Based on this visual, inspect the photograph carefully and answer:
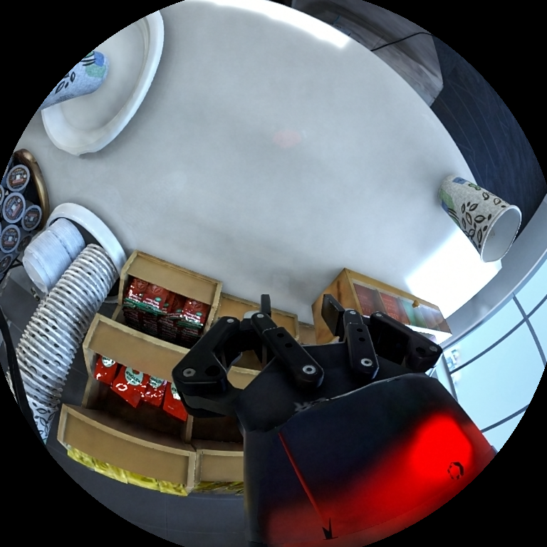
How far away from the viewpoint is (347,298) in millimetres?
274

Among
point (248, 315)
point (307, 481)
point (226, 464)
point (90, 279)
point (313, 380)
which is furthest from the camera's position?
point (90, 279)

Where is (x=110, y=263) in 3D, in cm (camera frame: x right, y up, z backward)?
(-27.1, 1.6, -25.2)

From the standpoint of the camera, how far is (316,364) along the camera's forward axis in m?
0.073

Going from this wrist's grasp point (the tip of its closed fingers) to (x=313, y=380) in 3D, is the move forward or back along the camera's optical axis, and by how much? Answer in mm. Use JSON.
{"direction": "back", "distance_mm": 107}

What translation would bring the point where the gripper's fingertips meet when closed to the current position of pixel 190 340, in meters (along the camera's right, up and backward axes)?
(-0.168, -0.093, -0.148)

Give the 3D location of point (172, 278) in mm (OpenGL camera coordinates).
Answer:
(-159, -8, -286)

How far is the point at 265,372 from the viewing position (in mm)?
77

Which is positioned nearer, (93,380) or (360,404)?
(360,404)

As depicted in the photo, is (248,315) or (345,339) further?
(248,315)

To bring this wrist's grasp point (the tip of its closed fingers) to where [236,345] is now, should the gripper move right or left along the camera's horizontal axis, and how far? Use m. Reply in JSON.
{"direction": "left", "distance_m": 0.041}

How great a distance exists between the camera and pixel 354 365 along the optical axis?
0.072 m

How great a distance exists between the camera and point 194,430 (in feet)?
0.917

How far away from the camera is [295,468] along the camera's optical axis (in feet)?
0.084

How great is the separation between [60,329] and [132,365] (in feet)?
0.391

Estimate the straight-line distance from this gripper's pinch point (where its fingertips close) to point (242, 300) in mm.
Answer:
201

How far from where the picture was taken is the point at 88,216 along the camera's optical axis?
20.3 centimetres

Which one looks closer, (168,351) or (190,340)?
(168,351)

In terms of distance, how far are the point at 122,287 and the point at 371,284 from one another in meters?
0.408

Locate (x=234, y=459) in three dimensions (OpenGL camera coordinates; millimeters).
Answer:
(-51, -246, -176)

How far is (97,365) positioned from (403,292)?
53.1cm

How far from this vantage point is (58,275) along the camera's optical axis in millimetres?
177

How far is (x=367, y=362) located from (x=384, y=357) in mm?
55

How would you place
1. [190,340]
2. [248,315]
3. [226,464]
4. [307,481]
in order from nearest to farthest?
[307,481]
[248,315]
[226,464]
[190,340]

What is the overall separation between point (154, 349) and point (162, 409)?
17.0 cm

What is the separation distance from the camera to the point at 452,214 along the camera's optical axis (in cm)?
17.8

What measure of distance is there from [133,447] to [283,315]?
13.20 inches
